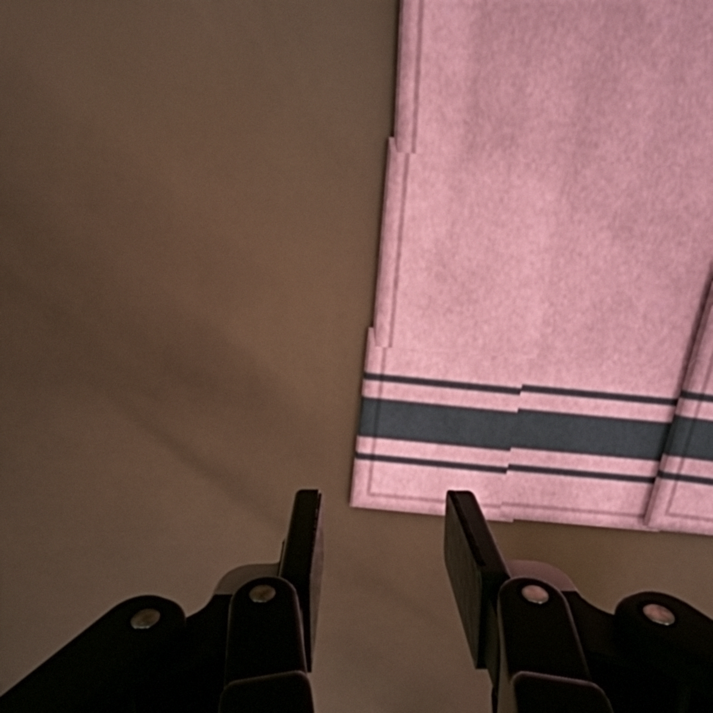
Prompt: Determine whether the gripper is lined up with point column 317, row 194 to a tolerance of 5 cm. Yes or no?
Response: No.

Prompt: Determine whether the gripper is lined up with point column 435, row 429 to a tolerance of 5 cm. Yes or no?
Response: Yes.

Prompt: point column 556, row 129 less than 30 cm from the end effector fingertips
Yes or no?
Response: Yes.

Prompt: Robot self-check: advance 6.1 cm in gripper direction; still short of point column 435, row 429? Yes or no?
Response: Yes.

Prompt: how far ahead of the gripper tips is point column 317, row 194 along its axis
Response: 9 cm.

